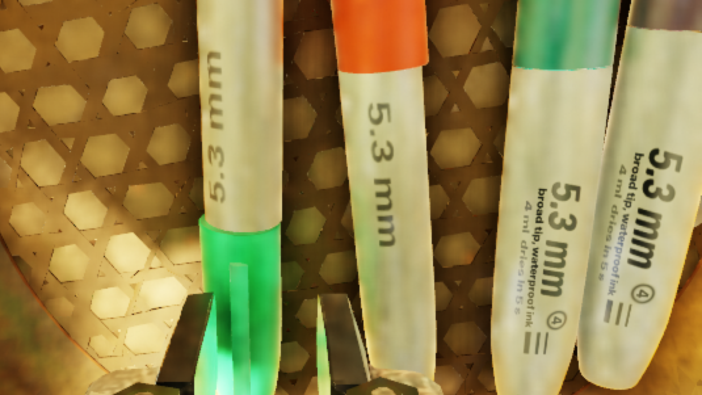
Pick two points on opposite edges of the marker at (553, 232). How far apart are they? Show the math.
True span ≈ 2.0 cm
Opposite edges: (497, 227), (591, 237)
Apparent span = √((591 − 497)² + (237 − 227)²) = 95 px
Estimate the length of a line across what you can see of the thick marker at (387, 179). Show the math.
True span ≈ 1.7 cm
Opposite edges: (349, 183), (427, 175)
Apparent span = √((427 − 349)² + (183 − 175)²) = 78 px
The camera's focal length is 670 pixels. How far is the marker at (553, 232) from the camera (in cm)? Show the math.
Distance = focal length × true span / apparent span = 670 × 2.0 / 95 = 14.1 cm
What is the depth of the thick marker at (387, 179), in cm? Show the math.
Distance = focal length × true span / apparent span = 670 × 1.7 / 78 = 14.6 cm
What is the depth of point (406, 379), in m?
0.118
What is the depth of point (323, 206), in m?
0.160
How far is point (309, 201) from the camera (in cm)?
16.0
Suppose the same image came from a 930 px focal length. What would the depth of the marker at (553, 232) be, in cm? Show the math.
Distance = focal length × true span / apparent span = 930 × 2.0 / 95 = 19.6 cm
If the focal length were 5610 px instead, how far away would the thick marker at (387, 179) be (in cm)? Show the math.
Distance = focal length × true span / apparent span = 5610 × 1.7 / 78 = 122.3 cm
